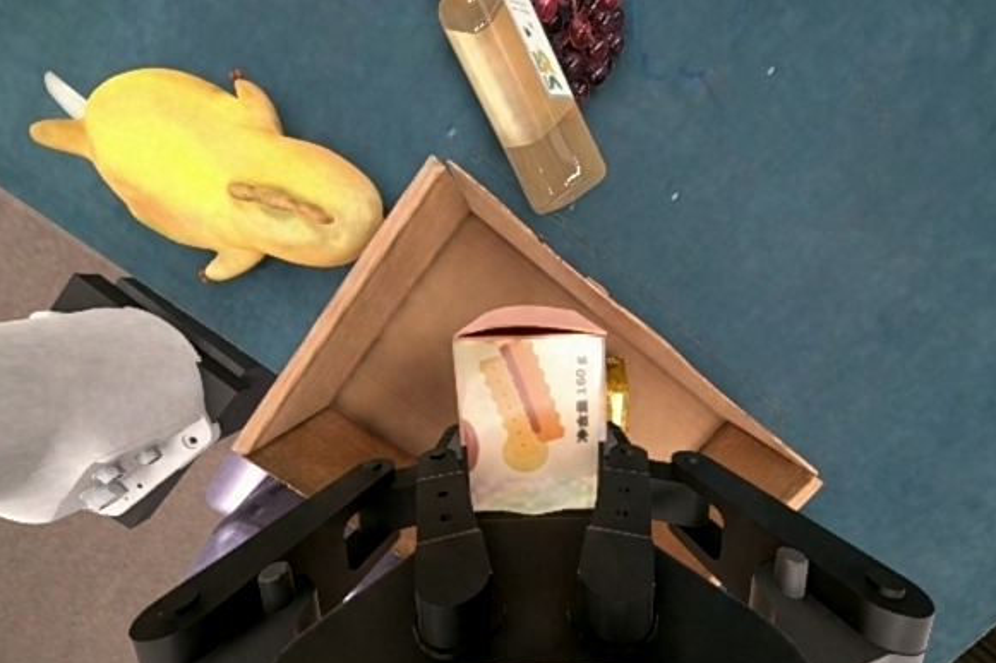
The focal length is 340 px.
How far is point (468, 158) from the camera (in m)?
0.318
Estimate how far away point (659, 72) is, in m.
0.308
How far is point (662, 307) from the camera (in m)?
0.349
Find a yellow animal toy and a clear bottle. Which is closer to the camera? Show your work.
Yellow animal toy: pixel (300, 203), depth ≈ 23.1 cm
Clear bottle: pixel (564, 170), depth ≈ 25.9 cm
Comparison: 23.1 < 25.9
Closer: yellow animal toy
